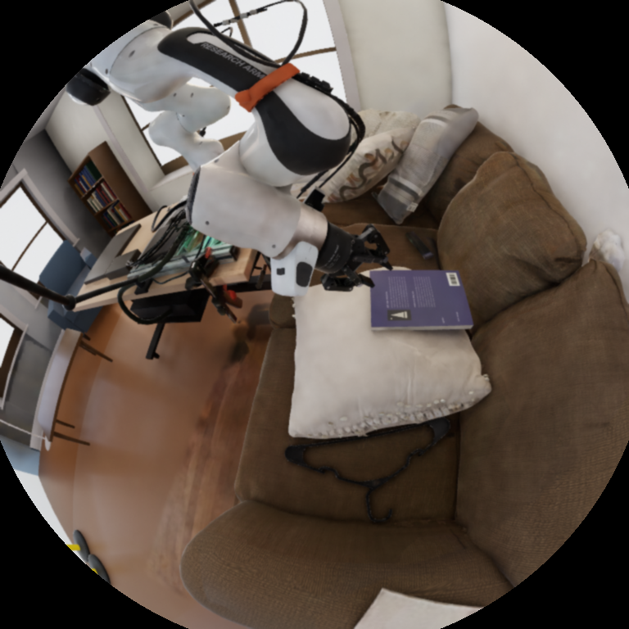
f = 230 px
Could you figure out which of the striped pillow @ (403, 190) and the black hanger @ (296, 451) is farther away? The striped pillow
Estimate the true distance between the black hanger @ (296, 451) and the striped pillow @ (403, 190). 0.969 m
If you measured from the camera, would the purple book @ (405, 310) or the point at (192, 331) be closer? The purple book @ (405, 310)
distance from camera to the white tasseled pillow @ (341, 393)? 0.457 m
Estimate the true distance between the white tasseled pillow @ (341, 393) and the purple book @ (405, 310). 0.224 m
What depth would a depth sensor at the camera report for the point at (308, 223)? 0.272 m
